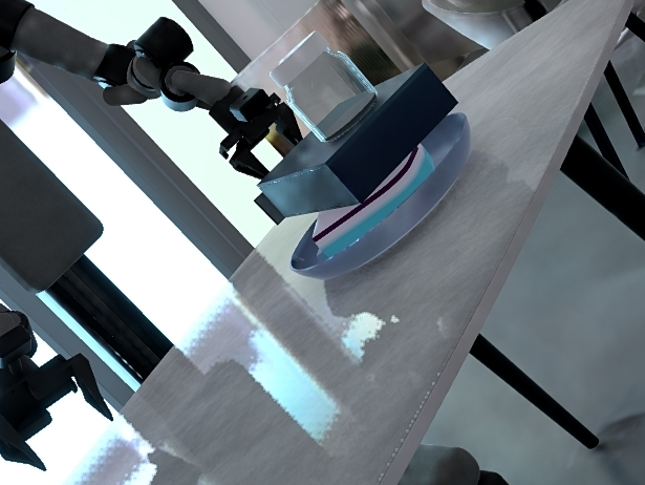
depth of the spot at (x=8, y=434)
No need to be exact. Roughly 1.02m
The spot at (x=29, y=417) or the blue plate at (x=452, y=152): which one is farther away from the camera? The spot at (x=29, y=417)
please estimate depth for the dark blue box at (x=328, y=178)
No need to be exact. Roughly 0.92m
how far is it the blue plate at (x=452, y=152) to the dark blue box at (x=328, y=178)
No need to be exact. Roughly 0.12m
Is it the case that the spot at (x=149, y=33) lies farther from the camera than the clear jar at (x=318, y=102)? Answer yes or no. Yes
